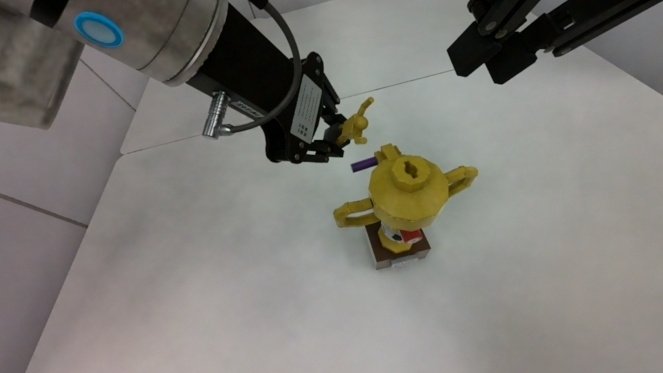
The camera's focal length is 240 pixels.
1. For this image, determine the depth of the yellow curved segmented bar at (353, 206). (Unit: metres) Just the number.
0.239
2. I'm wondering how far the lid at (388, 188) is from point (57, 42). (Unit: metres) Just the number.
0.243
3. Tell which is farther away: the lid at (388, 188) or point (558, 39).
lid at (388, 188)
4. How far does point (37, 32) lie from the point of view of this shot? (Unit: metres) Just the number.
0.108
